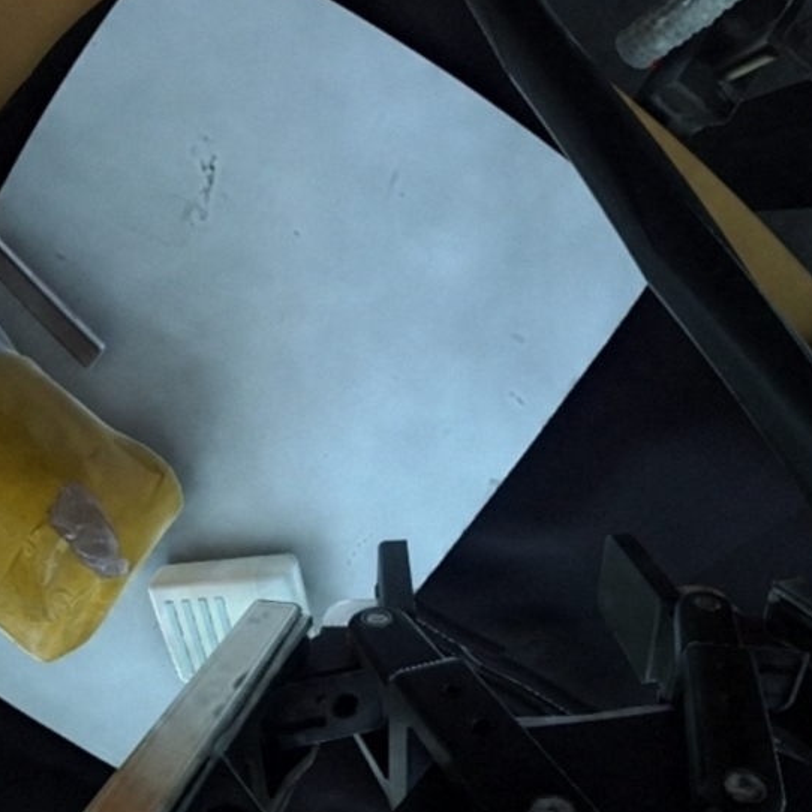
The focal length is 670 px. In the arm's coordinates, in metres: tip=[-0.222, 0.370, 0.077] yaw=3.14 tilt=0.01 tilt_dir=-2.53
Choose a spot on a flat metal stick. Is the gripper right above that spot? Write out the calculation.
Flat metal stick: pixel (51, 312)
Where the gripper would land: (472, 490)
Error right in the image ≈ -0.140 m
Error up in the image ≈ 0.064 m
Image right, in the arm's axes = (cos(yaw), sin(yaw)) = (cos(3.14), sin(3.14)) = (-1.000, 0.002)
Image up, in the arm's axes = (-sin(yaw), cos(yaw)) = (-0.002, -1.000)
Move = error right * image right + error up * image up = -0.140 * (-1.000, 0.002) + 0.064 * (-0.002, -1.000) = (0.140, -0.064) m
New position = tip + move = (-0.222, 0.370) + (0.140, -0.064) = (-0.082, 0.306) m
Distance to move = sqrt(0.140^2 + (-0.064)^2) = 0.154 m
Lined up (within 0.02 m)? 0.154 >= 0.02, so no
